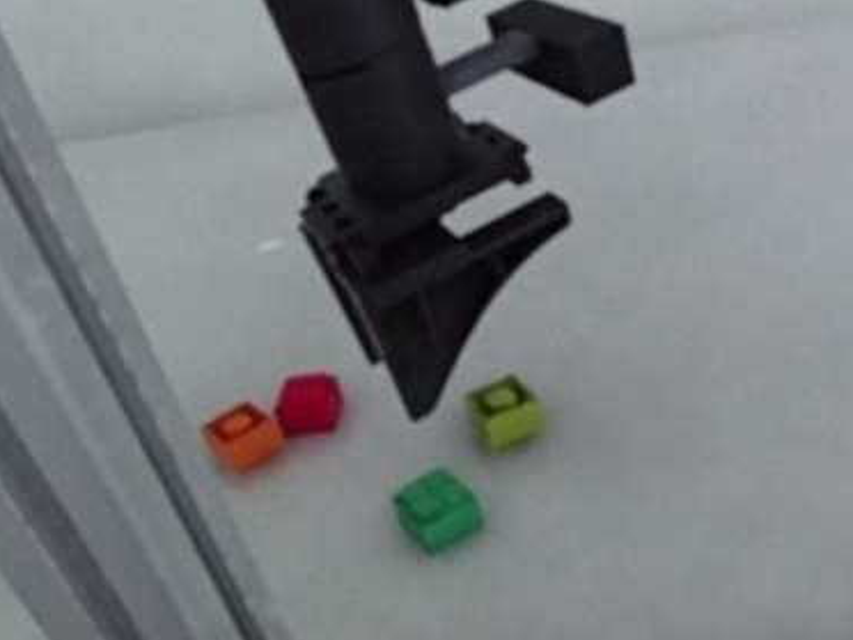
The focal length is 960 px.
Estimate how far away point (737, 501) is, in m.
0.459
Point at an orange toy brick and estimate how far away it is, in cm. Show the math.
Location: (246, 427)
Edge pixels: (214, 454), (274, 419)
Span in pixels = sqrt((274 - 214)**2 + (454 - 419)**2) = 69 px
Real span ~ 3.9 cm
Distance from the camera = focal length * real span / span in pixels = 960 * 3.9 / 69 = 54.3 cm
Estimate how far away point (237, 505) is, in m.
0.522
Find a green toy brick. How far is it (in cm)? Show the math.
Location: (434, 512)
Edge pixels: (418, 477), (456, 541)
Span in pixels = sqrt((456 - 418)**2 + (541 - 477)**2) = 74 px
Real span ~ 3.7 cm
Distance from the camera = focal length * real span / span in pixels = 960 * 3.7 / 74 = 48.0 cm
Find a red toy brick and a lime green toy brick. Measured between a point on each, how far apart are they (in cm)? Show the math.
Red toy brick: at (315, 395), depth ~ 55.0 cm
Lime green toy brick: at (519, 418), depth ~ 51.1 cm
Gap across the image ~ 11.8 cm
Depth gap = 55.0 - 51.1 = 3.9 cm
Distance = sqrt(gap across the image**2 + depth gap**2) = sqrt(11.8**2 + 3.9**2) = 12.4 cm
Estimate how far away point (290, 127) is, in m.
1.024
